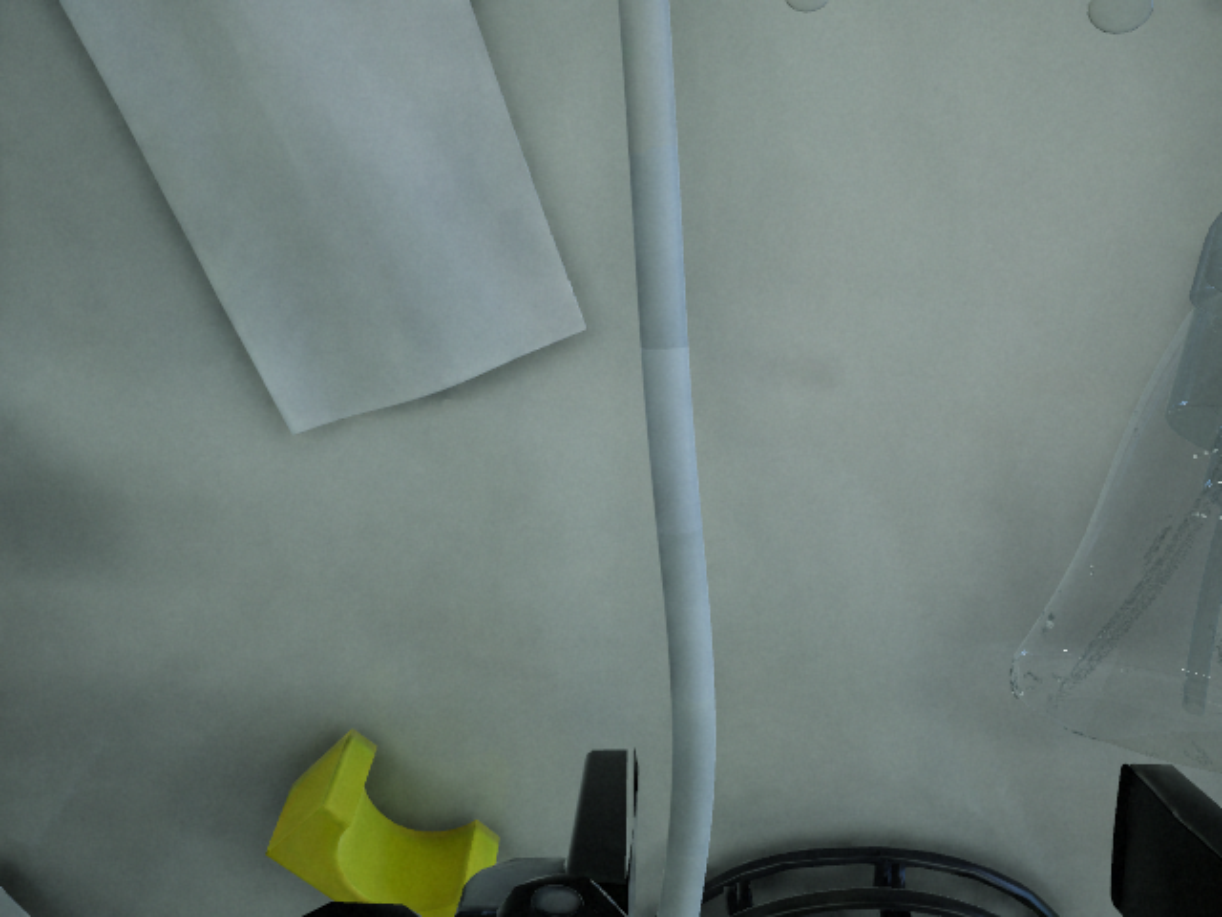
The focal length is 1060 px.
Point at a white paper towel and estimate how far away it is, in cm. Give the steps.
Location: (392, 251)
Edges: (178, 221), (505, 104)
Apparent size = √((505 − 178)² + (221 − 104)²) = 347 px
Actual size ≈ 8.4 cm
Distance from the camera = focal length × actual size / apparent size = 1060 × 8.4 / 347 = 25.7 cm
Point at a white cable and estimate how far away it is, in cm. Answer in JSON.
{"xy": [663, 409], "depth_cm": 19.7}
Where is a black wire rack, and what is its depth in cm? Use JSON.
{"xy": [886, 866], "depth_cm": 32.9}
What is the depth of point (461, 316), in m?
0.260
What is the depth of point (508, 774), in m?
0.331
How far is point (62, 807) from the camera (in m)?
0.341
